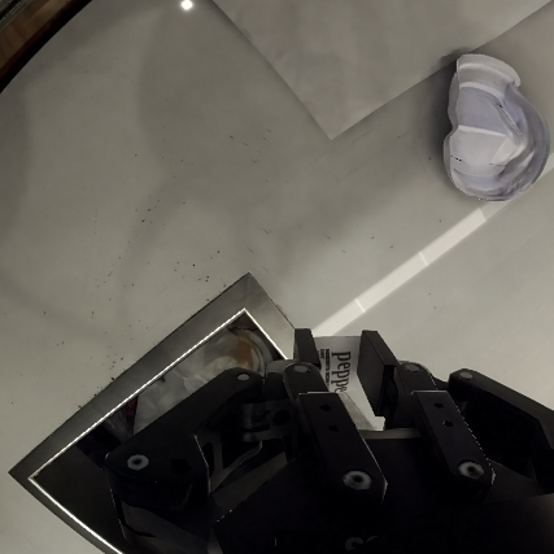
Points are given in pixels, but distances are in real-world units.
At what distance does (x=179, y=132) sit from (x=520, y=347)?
0.276 meters

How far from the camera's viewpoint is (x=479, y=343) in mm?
256

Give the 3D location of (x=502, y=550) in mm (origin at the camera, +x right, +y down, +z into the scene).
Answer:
(25, 29, 32)

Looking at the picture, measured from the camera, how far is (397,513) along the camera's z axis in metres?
0.066

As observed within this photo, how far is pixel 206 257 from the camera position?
0.236 metres

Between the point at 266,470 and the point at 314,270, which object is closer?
the point at 314,270

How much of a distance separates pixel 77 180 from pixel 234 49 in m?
0.122

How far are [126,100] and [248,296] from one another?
0.141 m

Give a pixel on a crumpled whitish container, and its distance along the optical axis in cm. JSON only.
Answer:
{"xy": [511, 144], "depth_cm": 20.6}

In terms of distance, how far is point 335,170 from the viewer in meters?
0.226

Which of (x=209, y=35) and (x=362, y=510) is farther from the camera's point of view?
(x=209, y=35)

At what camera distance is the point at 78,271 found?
0.770ft

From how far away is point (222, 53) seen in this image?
0.208 m

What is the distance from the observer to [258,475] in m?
0.349

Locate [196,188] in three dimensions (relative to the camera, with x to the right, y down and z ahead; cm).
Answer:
(-4.6, -5.2, 22.6)

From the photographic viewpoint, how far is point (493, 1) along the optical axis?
198 millimetres

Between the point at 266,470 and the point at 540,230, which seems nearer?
the point at 540,230

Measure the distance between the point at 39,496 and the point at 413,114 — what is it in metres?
0.421
